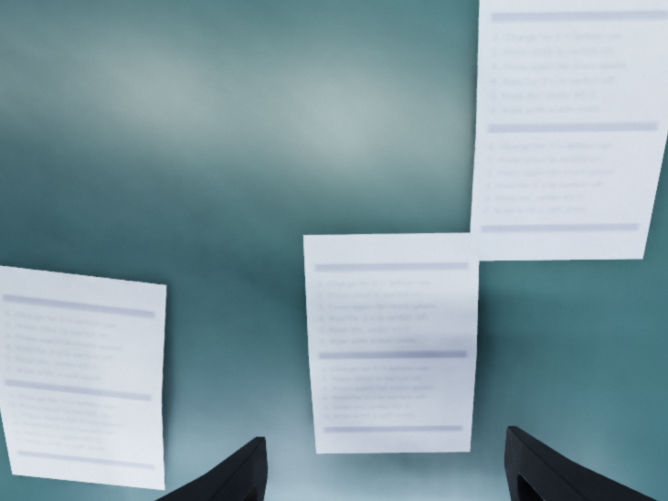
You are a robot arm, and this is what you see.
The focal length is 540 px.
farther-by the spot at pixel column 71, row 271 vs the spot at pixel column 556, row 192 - 2.5 cm
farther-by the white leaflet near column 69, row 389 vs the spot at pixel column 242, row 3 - 3.8 cm
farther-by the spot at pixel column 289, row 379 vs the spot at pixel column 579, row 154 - 3.7 cm
